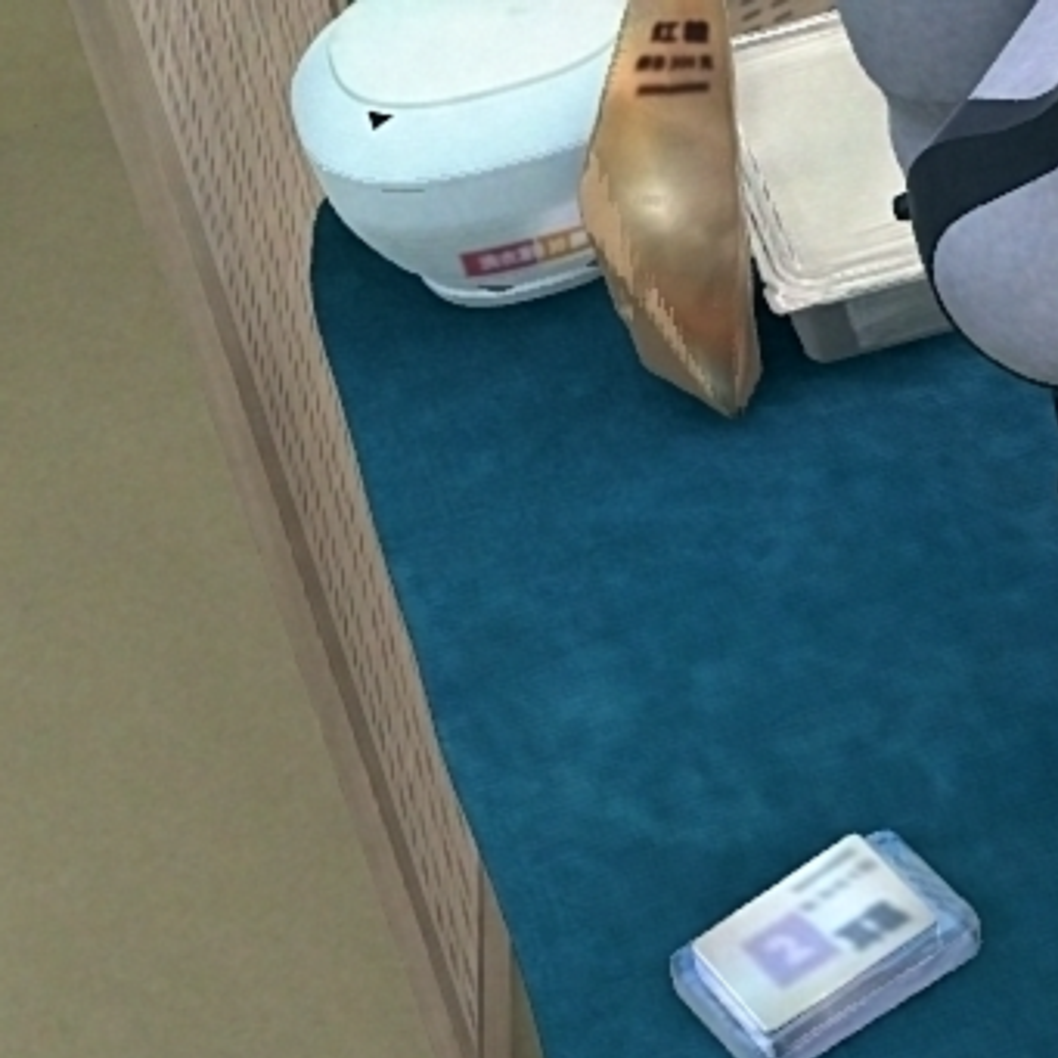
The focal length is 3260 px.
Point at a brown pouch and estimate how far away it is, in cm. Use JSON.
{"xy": [671, 246], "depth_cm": 133.2}
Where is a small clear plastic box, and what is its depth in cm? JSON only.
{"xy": [829, 960], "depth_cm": 118.7}
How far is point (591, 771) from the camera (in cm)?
128.5
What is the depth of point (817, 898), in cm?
120.5
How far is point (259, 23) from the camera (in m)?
1.658
